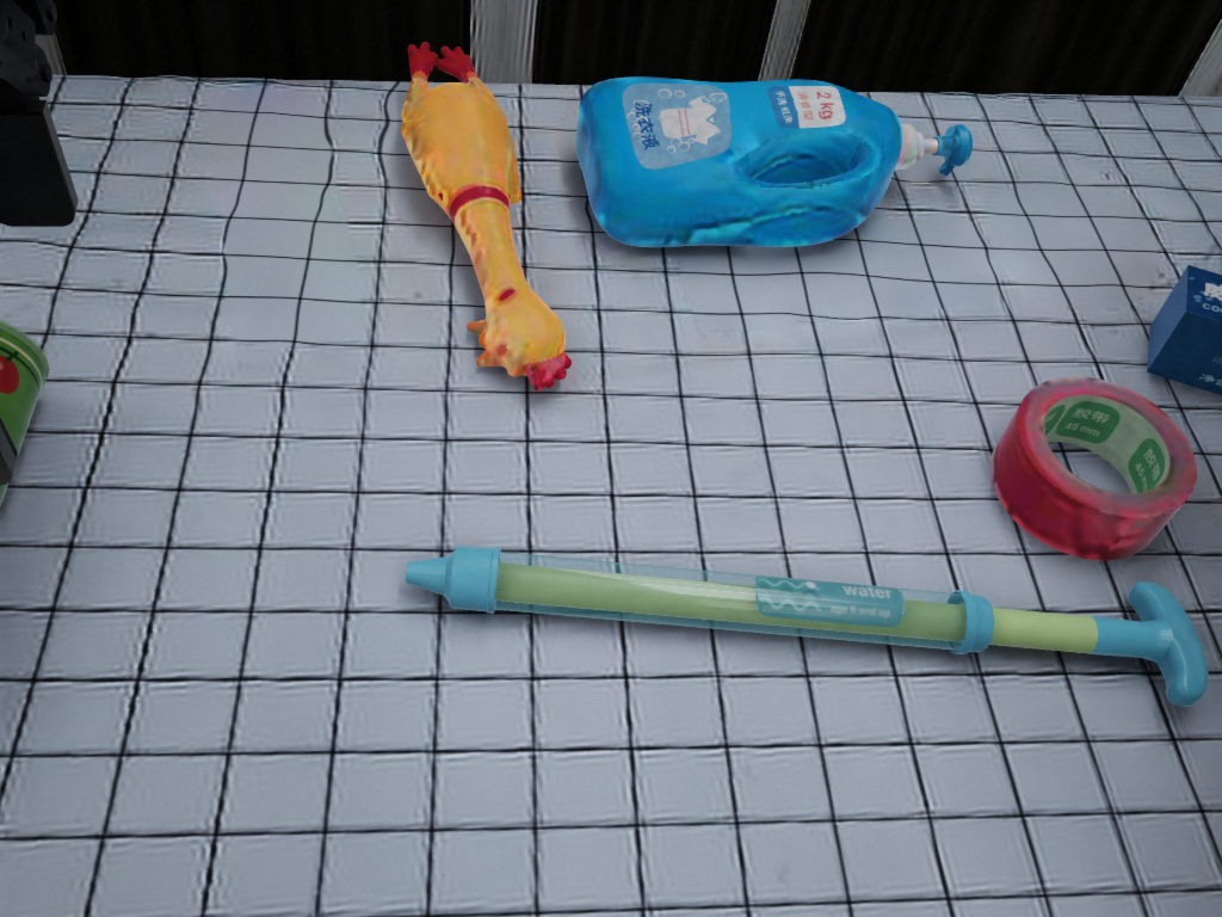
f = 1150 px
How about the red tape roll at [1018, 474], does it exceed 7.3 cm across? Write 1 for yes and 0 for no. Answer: 1
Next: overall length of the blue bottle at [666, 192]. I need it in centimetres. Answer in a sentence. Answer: End to end, the blue bottle at [666, 192] spans about 22.4 cm.
